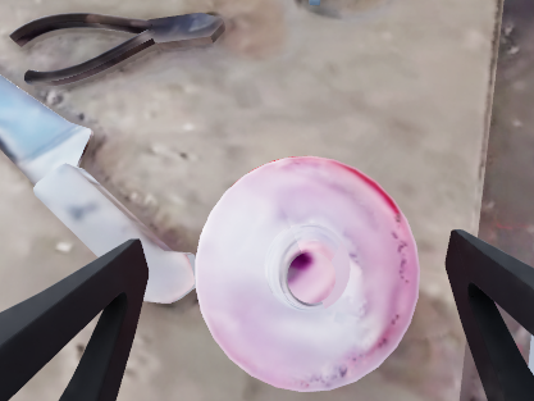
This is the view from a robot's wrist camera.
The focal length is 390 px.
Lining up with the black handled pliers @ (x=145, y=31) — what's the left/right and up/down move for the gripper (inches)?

4.3 inches left, 0.9 inches up.

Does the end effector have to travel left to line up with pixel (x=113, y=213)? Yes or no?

Yes.

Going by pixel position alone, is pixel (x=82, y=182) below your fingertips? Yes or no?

No.

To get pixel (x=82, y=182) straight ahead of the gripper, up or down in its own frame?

Down.

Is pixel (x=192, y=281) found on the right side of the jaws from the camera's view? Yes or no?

No.

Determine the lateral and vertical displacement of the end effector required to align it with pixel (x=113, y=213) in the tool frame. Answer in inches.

4.5 inches left, 2.8 inches down.

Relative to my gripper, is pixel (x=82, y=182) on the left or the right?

Left.

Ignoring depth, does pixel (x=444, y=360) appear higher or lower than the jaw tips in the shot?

Lower.

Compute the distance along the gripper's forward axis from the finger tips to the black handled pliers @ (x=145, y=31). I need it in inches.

8.1 inches.

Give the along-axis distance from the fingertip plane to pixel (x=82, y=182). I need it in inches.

4.9 inches.

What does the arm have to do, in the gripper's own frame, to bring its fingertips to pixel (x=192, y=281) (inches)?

2.4 inches left, 3.9 inches down, 3.3 inches forward.

